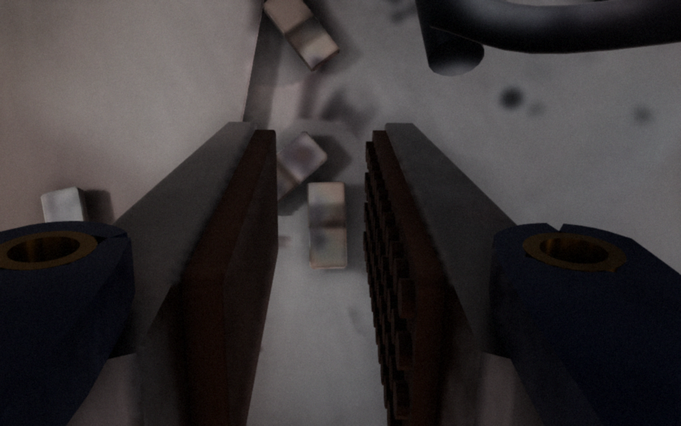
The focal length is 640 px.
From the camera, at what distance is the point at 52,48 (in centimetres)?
11.6

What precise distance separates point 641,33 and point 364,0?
0.224 feet

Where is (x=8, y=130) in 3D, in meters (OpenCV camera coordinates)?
(-0.059, -0.014, 0.114)

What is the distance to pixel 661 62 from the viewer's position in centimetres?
12.2

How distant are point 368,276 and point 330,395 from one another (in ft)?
0.111

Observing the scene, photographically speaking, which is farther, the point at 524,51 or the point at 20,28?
the point at 20,28

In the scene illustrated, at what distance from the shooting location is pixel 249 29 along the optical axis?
0.384 feet

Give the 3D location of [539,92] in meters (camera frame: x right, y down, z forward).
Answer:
(0.037, -0.023, 0.120)

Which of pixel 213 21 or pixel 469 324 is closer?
pixel 469 324

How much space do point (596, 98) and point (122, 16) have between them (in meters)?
0.089

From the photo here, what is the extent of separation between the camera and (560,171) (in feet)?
0.389

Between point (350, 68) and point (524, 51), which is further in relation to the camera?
point (350, 68)

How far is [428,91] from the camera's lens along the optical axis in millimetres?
120

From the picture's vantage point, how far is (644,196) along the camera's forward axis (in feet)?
0.389

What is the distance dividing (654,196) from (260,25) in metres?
0.079

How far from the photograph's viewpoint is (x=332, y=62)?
0.120 m

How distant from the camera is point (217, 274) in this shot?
0.159ft

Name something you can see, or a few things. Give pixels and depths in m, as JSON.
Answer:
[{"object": "small cream rectangular block", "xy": [324, 225], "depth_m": 0.113}]
